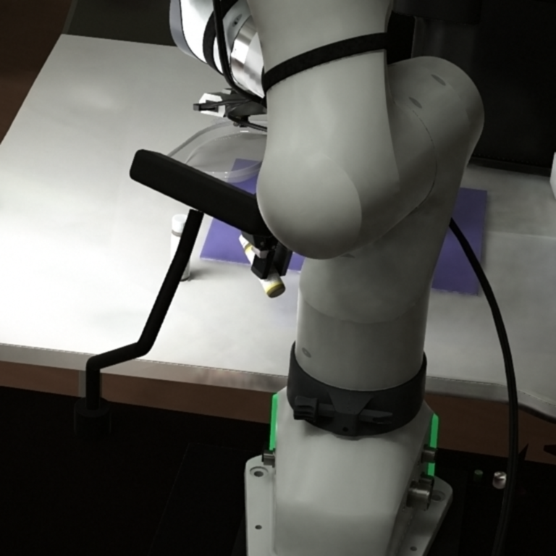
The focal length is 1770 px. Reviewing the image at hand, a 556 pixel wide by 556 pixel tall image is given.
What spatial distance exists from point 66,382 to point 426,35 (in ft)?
3.77

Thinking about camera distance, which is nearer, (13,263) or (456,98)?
(456,98)

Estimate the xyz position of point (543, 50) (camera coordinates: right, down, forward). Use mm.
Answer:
(335, -287, 2230)

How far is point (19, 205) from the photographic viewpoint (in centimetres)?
216.2

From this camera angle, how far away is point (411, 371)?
1488 mm

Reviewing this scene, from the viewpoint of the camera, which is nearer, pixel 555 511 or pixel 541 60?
pixel 555 511

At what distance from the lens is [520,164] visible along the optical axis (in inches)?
90.64

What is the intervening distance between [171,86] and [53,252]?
487 mm

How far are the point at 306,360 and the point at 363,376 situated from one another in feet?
0.17

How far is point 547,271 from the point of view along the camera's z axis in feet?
6.89

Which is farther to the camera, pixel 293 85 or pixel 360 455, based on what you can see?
pixel 360 455

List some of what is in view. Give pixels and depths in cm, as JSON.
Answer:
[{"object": "white bottle", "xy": [270, 284], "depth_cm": 194.4}]

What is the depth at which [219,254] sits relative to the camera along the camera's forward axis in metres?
2.08

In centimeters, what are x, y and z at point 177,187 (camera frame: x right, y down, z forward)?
(-9.1, -8.2, 159.3)

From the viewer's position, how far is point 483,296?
6.702 feet

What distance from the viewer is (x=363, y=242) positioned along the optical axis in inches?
53.03

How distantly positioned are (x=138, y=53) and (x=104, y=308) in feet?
2.29

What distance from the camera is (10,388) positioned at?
5.908ft
